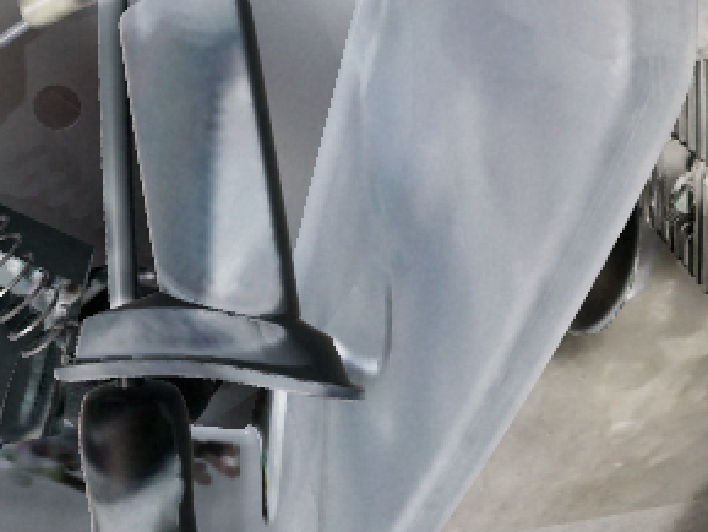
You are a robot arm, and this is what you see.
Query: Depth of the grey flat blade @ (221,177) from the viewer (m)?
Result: roughly 0.092 m
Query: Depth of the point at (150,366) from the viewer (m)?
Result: roughly 0.086 m
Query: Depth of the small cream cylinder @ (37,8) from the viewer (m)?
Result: roughly 0.100 m
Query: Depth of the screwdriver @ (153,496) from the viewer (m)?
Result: roughly 0.100 m
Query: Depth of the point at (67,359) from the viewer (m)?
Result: roughly 0.127 m
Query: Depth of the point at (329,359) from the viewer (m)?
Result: roughly 0.099 m
